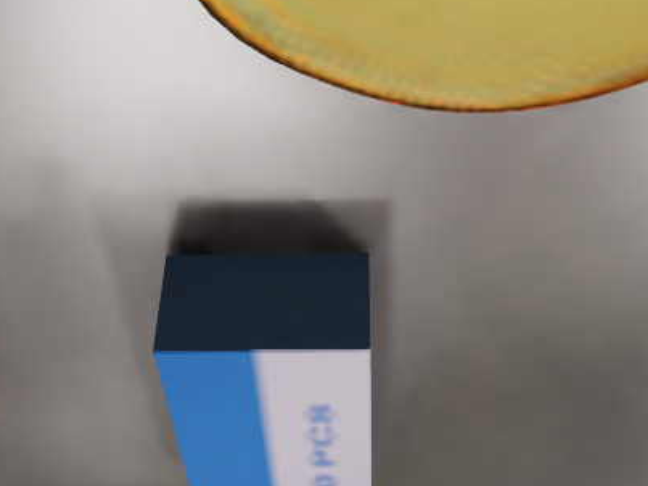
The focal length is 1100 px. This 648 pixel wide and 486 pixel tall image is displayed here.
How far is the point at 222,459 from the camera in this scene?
0.215 metres

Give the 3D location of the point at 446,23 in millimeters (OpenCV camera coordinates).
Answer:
(14, -24, 122)

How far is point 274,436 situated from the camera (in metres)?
0.208

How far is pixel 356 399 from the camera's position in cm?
19.8

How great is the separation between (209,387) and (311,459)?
0.101 feet

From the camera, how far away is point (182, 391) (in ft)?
0.645

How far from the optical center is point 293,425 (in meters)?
0.205

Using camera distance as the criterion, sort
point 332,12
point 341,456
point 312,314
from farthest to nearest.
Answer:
1. point 341,456
2. point 312,314
3. point 332,12

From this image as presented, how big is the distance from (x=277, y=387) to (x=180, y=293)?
0.024 metres

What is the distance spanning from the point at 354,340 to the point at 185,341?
0.095ft

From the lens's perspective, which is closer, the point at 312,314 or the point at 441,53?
the point at 441,53

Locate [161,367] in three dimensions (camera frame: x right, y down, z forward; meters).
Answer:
(-0.028, 0.022, 0.191)

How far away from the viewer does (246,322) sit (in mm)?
192

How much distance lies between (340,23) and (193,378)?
3.54 inches

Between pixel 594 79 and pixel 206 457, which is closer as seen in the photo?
pixel 594 79

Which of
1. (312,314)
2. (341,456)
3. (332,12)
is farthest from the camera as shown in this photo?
(341,456)

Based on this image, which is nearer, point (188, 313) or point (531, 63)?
point (531, 63)

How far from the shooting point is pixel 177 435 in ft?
0.682

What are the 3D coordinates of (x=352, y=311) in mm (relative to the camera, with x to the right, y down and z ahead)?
(5, 12, 192)

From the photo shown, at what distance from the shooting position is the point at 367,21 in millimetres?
122

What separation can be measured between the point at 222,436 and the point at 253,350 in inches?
1.12

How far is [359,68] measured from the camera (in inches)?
4.97
